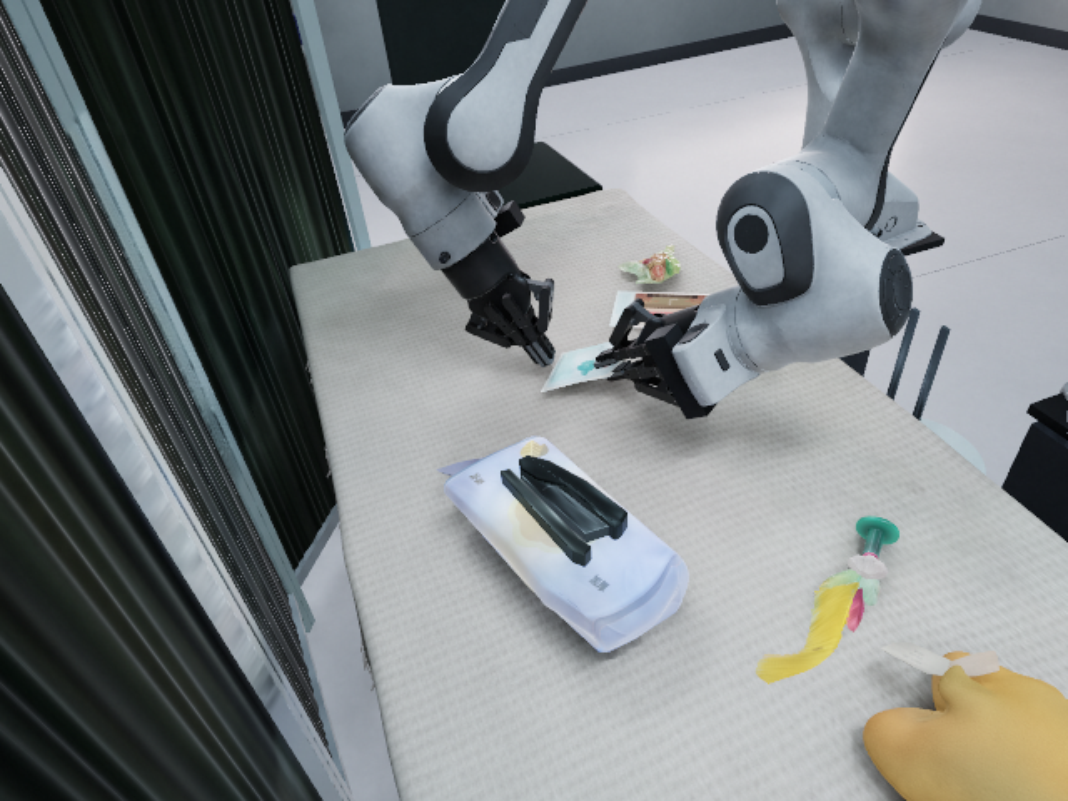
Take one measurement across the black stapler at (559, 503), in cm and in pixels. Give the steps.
True size ≈ 5.7 cm
Opposite edges: (538, 523), (586, 480)
Size in pixels = √((586 - 538)² + (523 - 480)²) = 64 px
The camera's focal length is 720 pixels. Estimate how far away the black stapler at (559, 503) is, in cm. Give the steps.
Depth = focal length × true size / size in pixels = 720 × 5.7 / 64 = 64.1 cm
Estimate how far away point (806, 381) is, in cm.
84.9
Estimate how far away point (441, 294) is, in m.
1.077
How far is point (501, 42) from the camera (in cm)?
62.0
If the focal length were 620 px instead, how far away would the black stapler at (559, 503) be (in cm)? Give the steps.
Depth = focal length × true size / size in pixels = 620 × 5.7 / 64 = 55.2 cm
